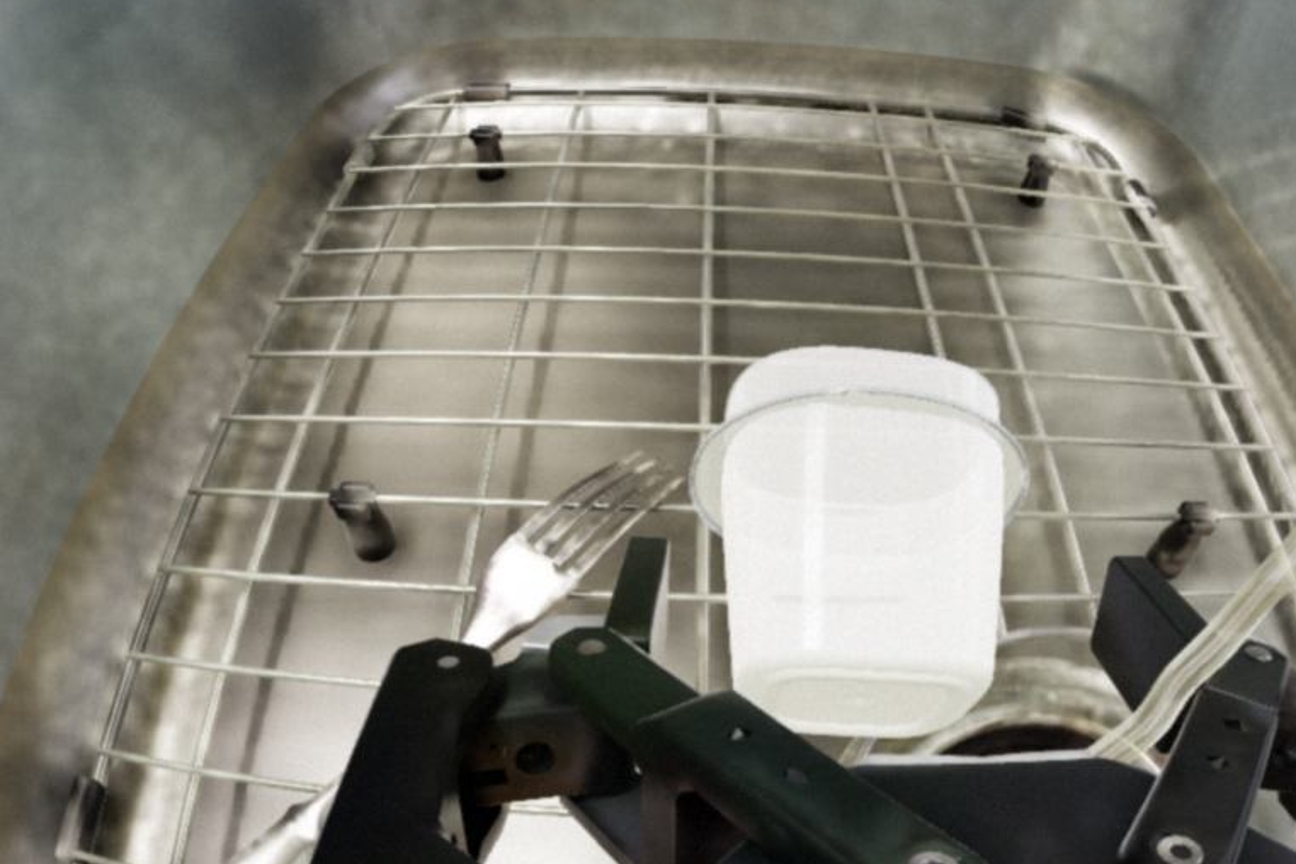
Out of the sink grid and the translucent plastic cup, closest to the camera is the translucent plastic cup.
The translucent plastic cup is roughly six centimetres across.
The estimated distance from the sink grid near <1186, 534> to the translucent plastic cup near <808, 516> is fourteen centimetres.
